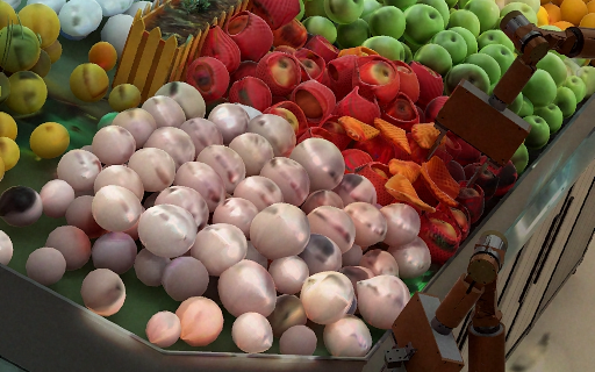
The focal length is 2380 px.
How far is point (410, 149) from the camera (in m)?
4.481
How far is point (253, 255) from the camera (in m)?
4.027
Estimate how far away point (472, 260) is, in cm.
369.7
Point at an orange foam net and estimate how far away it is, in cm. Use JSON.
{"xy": [446, 197], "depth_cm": 437.7}
